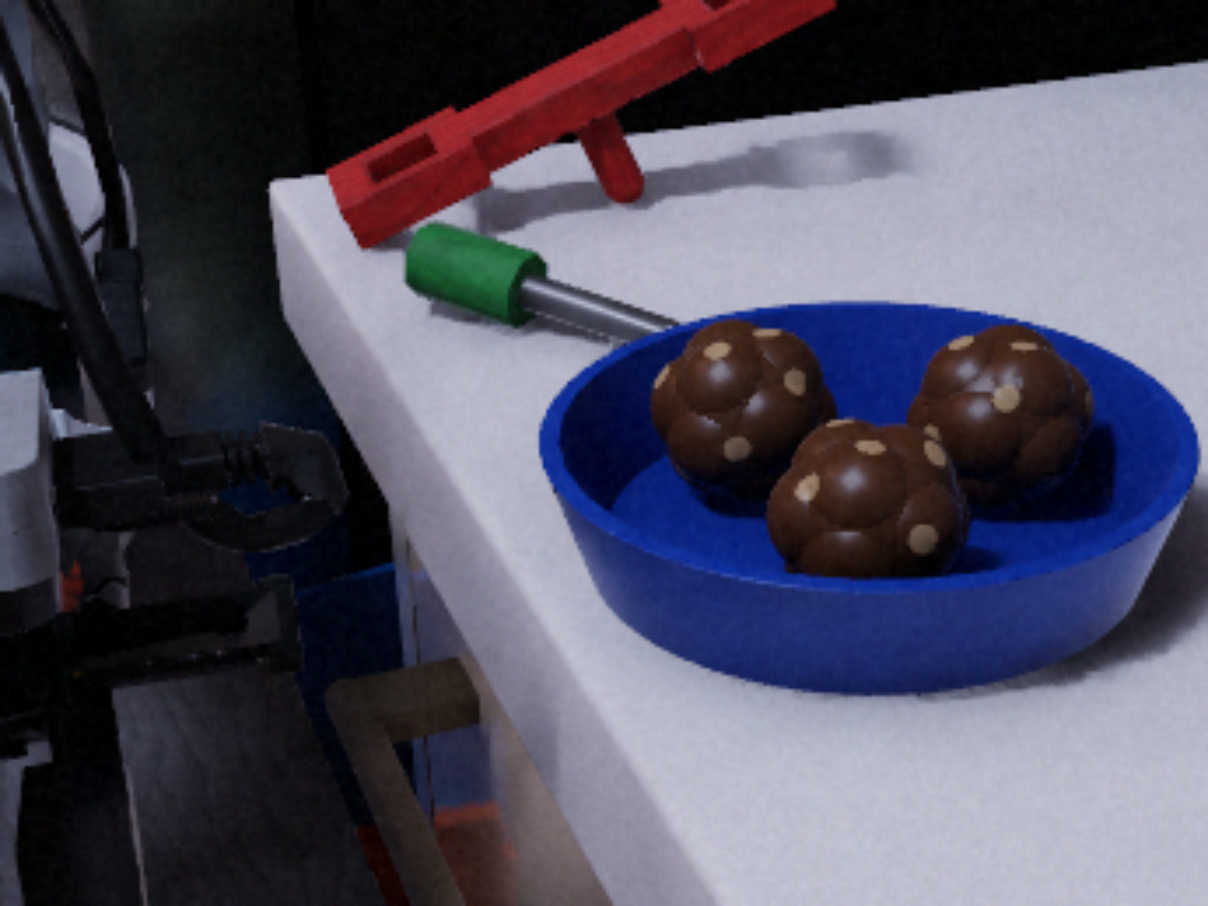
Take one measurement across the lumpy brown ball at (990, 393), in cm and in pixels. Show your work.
True size ~ 2.9 cm
Edges: (952, 342), (1058, 486)
Size in the image = sqrt((1058 - 952)**2 + (486 - 342)**2) = 179 px
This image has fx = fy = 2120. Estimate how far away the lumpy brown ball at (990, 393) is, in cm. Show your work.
Depth = focal length * true size / size in the image = 2120 * 2.9 / 179 = 34.3 cm
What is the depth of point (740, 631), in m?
0.306
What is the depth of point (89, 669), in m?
0.328
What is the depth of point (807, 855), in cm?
27.8
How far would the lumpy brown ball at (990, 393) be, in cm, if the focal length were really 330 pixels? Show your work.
Depth = focal length * true size / size in the image = 330 * 2.9 / 179 = 5.3 cm
